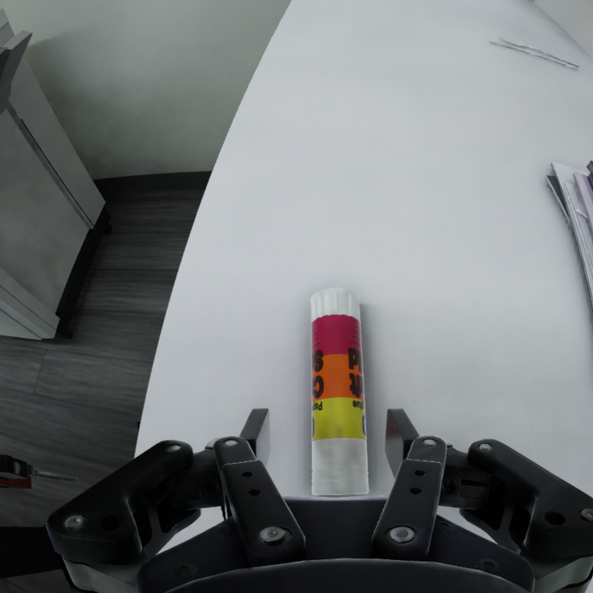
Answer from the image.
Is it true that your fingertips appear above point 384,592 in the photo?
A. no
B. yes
B
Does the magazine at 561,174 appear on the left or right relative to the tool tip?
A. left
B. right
B
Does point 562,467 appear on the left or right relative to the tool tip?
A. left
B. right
B
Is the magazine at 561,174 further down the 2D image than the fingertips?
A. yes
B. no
B
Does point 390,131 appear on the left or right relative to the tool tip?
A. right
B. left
A
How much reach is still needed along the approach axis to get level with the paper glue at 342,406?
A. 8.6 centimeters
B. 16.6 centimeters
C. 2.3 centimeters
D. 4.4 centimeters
C
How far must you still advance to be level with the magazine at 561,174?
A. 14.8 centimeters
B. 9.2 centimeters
A
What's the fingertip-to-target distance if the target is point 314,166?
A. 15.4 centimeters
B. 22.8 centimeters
B
